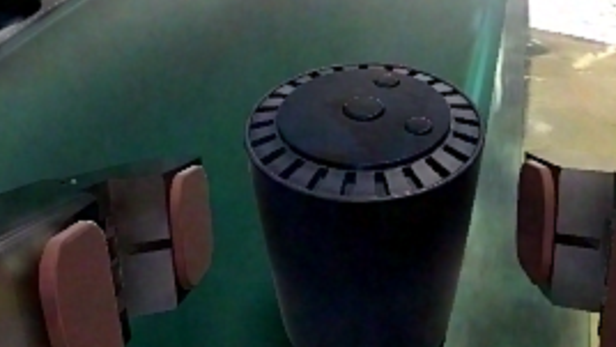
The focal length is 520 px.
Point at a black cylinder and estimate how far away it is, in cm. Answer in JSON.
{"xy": [343, 207], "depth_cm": 10.9}
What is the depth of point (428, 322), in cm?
15.0
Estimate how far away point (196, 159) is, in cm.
14.3
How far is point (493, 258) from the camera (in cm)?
18.7
